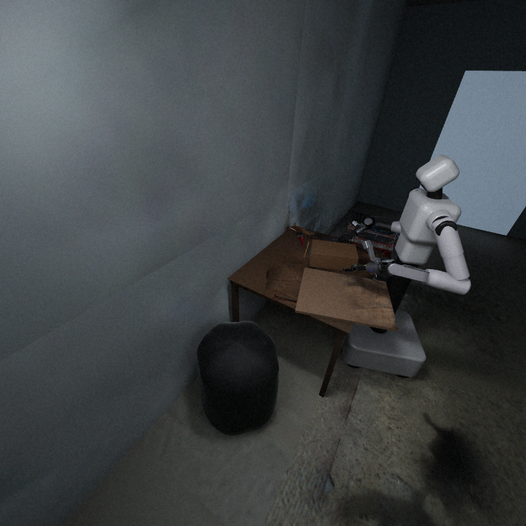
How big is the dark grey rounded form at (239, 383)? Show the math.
Actual size ≈ 64.0 cm
Edge pixels: (234, 321), (244, 432)
Size in the image = √((244 - 234)² + (432 - 321)²) = 111 px
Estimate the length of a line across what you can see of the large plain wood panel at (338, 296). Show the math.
Actual size ≈ 52.9 cm
Edge pixels: (300, 289), (392, 306)
Size in the image = √((392 - 300)² + (306 - 289)²) = 94 px
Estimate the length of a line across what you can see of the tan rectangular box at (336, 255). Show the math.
Actual size ≈ 31.8 cm
Edge pixels: (310, 252), (358, 258)
Size in the image = √((358 - 310)² + (258 - 252)²) = 48 px
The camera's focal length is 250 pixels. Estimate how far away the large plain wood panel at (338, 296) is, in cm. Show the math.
Depth = focal length · actual size / size in the image = 250 · 52.9 / 94 = 140.7 cm
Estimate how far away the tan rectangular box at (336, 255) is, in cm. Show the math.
Depth = focal length · actual size / size in the image = 250 · 31.8 / 48 = 165.6 cm
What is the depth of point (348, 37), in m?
2.07
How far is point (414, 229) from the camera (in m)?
1.33
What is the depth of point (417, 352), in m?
1.73
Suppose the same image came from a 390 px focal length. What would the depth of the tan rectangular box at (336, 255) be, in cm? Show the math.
Depth = focal length · actual size / size in the image = 390 · 31.8 / 48 = 258.4 cm
